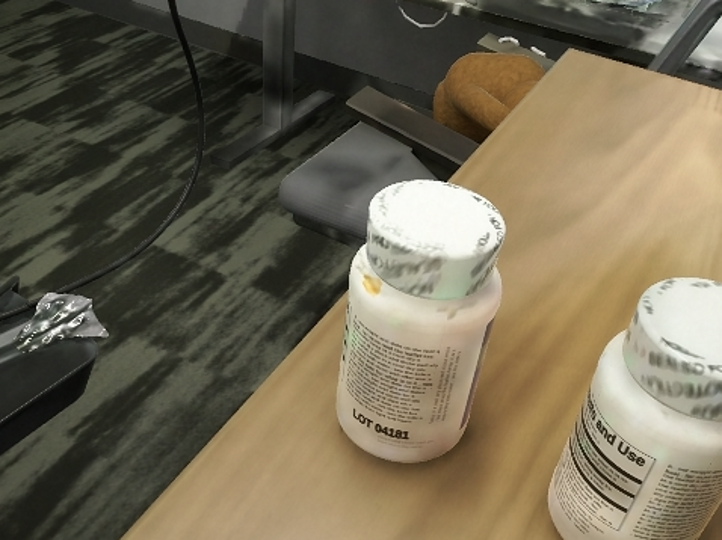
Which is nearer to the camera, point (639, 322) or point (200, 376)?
point (639, 322)

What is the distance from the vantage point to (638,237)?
386 millimetres

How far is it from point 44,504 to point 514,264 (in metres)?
1.346

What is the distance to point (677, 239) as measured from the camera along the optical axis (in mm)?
388

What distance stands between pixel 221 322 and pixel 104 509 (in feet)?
1.847

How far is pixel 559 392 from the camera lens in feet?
0.968

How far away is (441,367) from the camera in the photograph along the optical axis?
23.3 cm

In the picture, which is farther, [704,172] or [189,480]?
[704,172]

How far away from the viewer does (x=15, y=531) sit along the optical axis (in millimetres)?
1403

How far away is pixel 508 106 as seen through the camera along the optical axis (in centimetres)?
147.9

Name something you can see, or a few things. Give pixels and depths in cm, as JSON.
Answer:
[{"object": "white supplement bottle", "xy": [632, 478], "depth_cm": 21.1}]

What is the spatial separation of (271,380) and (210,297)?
1.715m

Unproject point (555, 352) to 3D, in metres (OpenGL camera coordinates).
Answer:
(0.077, -0.033, -0.313)

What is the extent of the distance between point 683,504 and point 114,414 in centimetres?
156.9

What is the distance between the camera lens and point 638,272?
0.363m

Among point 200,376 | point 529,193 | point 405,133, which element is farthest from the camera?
point 200,376

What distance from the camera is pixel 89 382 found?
1706 millimetres

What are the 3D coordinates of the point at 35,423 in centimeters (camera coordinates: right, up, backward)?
(-17.5, -8.3, -42.7)
